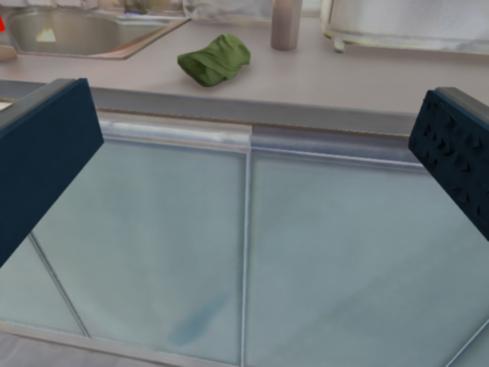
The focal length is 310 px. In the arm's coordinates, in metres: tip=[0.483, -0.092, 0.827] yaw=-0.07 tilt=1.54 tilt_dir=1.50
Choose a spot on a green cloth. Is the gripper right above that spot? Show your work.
Green cloth: at (206, 74)
Where the gripper would land: below the image
Gap right in the image: about -0.047 m
Gap up in the image: about 0.259 m
Image right, in the arm's axes = (cos(yaw), sin(yaw)) = (cos(-0.07), sin(-0.07)) = (0.998, -0.070)
Image up, in the arm's axes = (-sin(yaw), cos(yaw)) = (0.070, 0.998)
Move = gap right * image right + gap up * image up = -0.047 * (0.998, -0.070) + 0.259 * (0.070, 0.998) = (-0.029, 0.262) m
Goal = tip + move = (0.483, -0.092) + (-0.029, 0.262) = (0.454, 0.170) m
Distance to move = sqrt((-0.029)^2 + 0.262^2) = 0.264 m
Lined up (within 0.02 m)? 0.264 >= 0.02, so no
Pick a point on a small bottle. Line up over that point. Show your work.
Small bottle: at (283, 29)
Where the gripper would land: below the image
Gap right in the image: about 0.048 m
Gap up in the image: about 0.415 m
Image right, in the arm's axes = (cos(yaw), sin(yaw)) = (cos(-0.07), sin(-0.07)) = (0.998, -0.070)
Image up, in the arm's axes = (-sin(yaw), cos(yaw)) = (0.070, 0.998)
Move = gap right * image right + gap up * image up = 0.048 * (0.998, -0.070) + 0.415 * (0.070, 0.998) = (0.077, 0.411) m
Goal = tip + move = (0.483, -0.092) + (0.077, 0.411) = (0.560, 0.319) m
Distance to move = sqrt(0.077^2 + 0.411^2) = 0.418 m
Lined up already (within 0.02 m)? 0.418 >= 0.02, so no
